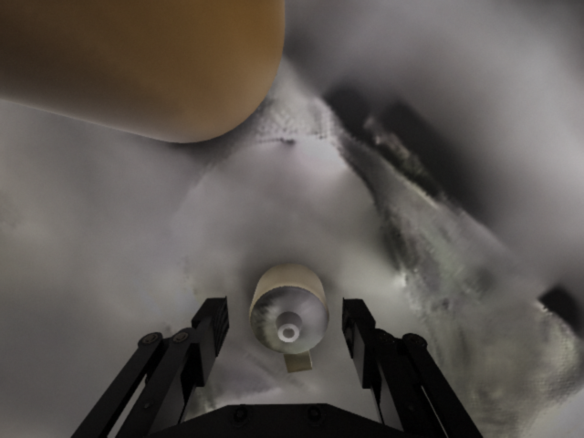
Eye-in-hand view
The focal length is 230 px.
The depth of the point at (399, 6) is 10cm.
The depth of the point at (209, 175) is 11cm.
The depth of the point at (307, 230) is 12cm.
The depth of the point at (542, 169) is 11cm.
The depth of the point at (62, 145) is 11cm.
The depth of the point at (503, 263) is 12cm.
